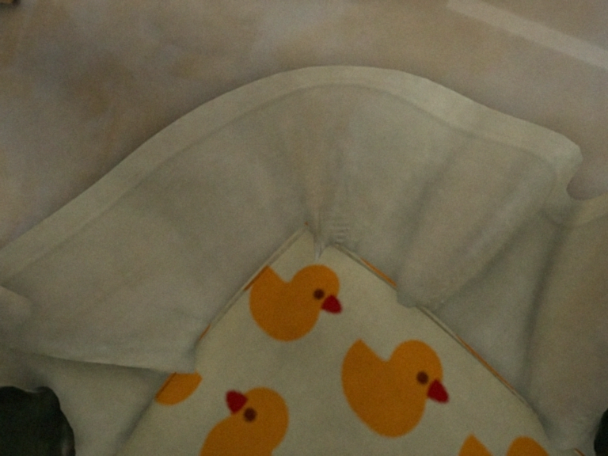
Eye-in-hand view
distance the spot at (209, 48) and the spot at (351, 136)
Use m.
0.059 m
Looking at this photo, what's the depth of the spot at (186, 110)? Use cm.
11.4 cm
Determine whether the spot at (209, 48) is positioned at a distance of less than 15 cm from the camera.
yes
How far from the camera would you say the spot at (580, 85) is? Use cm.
11.0 cm
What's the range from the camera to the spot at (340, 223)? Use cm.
8.0 cm
